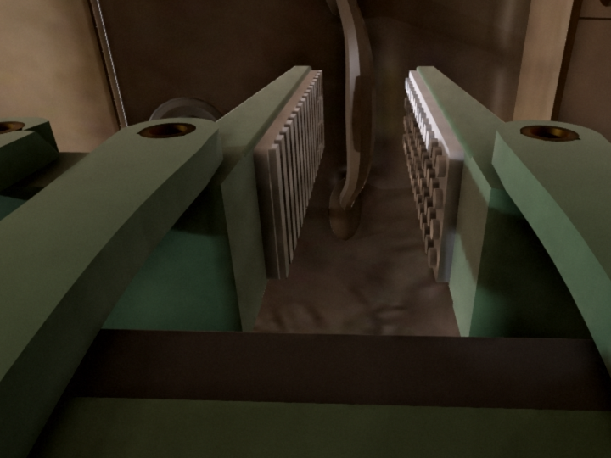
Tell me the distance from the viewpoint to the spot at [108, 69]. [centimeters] 13.1
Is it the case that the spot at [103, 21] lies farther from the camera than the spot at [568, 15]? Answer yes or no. no
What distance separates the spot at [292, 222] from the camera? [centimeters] 7.6
